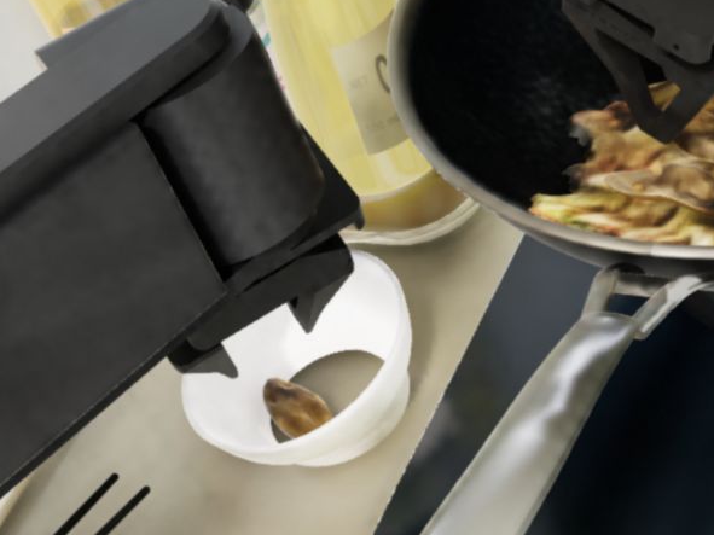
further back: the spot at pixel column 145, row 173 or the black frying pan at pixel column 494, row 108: the black frying pan at pixel column 494, row 108
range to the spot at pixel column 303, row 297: 24.1 inches
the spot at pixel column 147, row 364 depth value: 17.2 inches
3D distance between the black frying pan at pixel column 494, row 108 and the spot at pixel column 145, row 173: 10.9 inches
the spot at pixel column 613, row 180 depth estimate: 24.7 inches
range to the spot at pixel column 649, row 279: 19.2 inches
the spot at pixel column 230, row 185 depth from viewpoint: 17.2 inches
